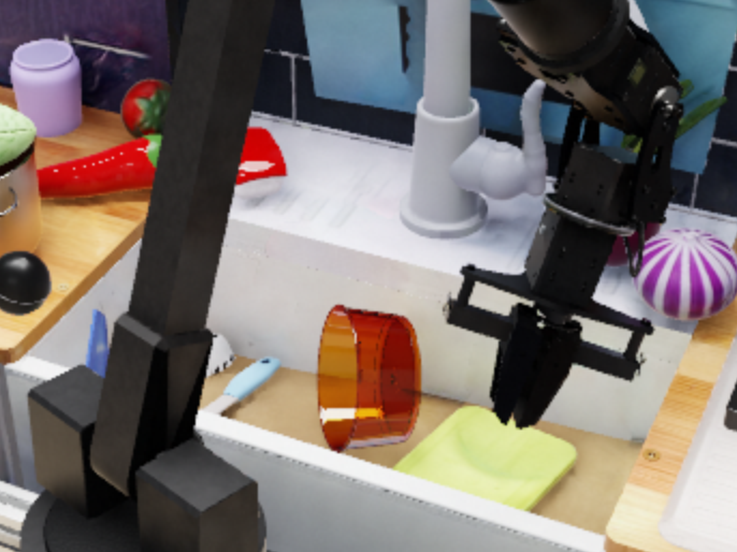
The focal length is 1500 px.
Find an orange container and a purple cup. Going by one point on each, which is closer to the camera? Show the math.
Orange container: at (351, 411), depth: about 89.4 cm
Purple cup: at (50, 104), depth: about 99.6 cm
Comparison: 89.4 < 99.6
Answer: orange container
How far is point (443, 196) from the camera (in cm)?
88.5
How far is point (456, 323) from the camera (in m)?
0.731
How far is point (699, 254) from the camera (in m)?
0.799
